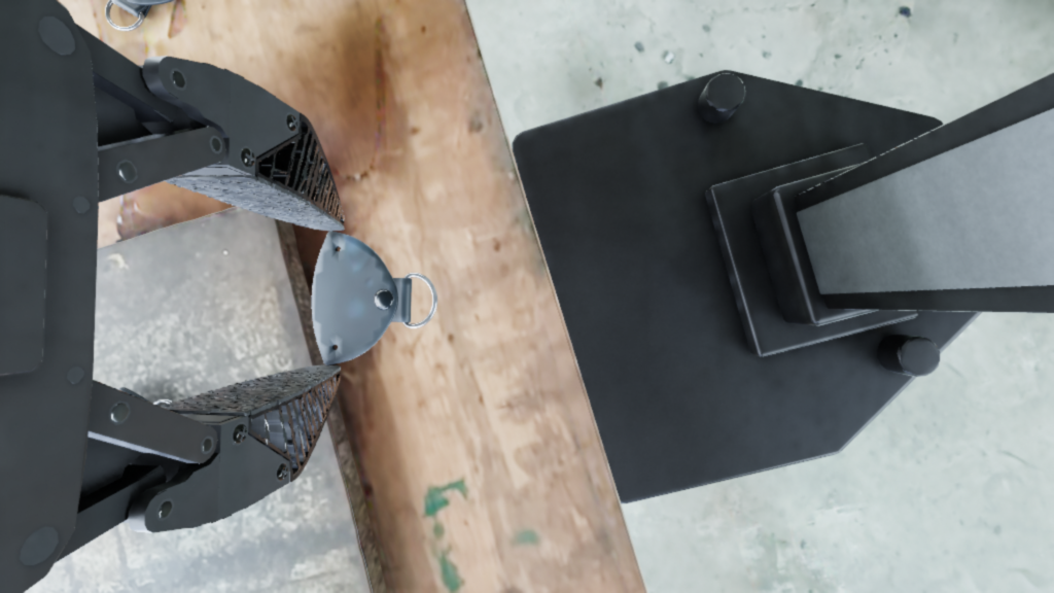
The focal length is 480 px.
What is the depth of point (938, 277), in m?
0.394
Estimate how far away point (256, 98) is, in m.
0.126
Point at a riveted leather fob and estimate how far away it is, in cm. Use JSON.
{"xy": [338, 298], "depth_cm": 19.1}
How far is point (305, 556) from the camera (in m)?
0.226
